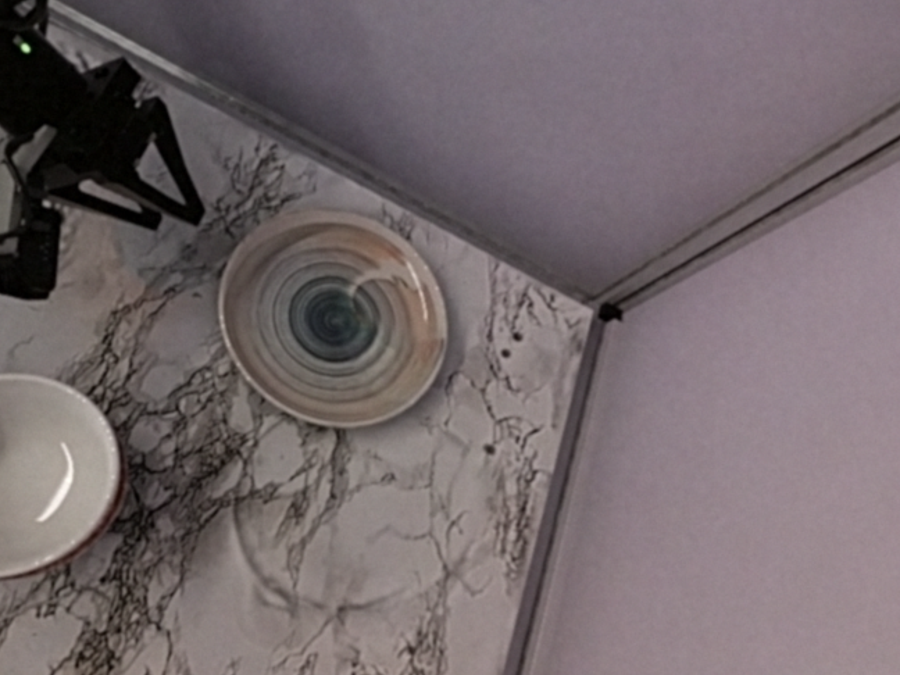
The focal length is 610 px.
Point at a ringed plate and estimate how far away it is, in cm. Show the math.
Position in the image: (374, 342)
Edge pixels: (219, 317), (447, 317)
Size in pixels = 447 - 219 = 228 px
Actual size ≈ 19.4 cm
Depth = focal length × actual size / size in pixels = 610 × 19.4 / 228 = 51.9 cm
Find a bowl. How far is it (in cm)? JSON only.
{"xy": [7, 484], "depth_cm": 39.0}
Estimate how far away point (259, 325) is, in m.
0.50
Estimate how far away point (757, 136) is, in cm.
46.3
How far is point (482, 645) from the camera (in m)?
0.51
